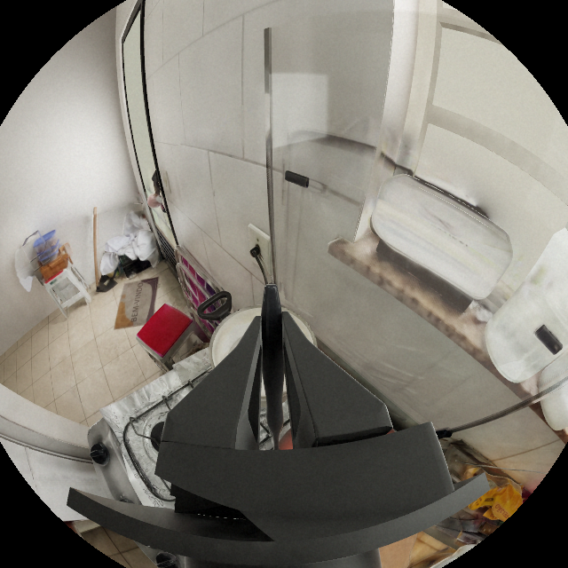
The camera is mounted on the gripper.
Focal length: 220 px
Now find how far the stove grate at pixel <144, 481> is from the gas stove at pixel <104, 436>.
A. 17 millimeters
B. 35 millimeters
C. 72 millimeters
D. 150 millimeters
D.

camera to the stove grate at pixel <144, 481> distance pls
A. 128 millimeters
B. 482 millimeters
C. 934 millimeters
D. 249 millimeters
D.

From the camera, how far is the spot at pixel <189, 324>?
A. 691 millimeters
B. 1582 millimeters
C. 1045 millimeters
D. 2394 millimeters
C.

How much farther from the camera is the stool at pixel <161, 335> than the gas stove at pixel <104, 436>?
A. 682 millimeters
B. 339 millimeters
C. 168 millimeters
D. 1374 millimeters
A.

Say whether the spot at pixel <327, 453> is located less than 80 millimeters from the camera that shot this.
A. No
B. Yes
B.

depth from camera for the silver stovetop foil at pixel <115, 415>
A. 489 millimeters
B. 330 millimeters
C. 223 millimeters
B.

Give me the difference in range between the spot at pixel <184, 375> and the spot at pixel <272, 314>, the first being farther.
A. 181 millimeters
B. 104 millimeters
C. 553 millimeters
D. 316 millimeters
D.

